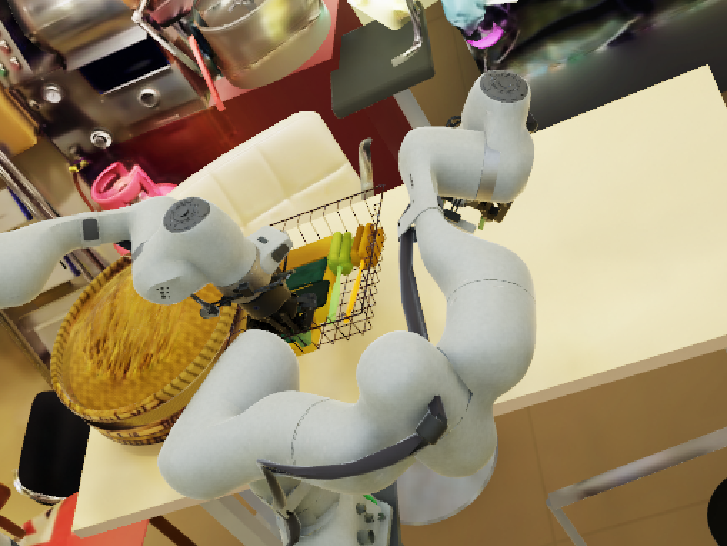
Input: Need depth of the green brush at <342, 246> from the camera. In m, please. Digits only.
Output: 1.96
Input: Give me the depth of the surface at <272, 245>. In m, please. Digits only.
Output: 1.64
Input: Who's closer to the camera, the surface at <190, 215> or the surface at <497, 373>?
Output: surface at <497, 373>
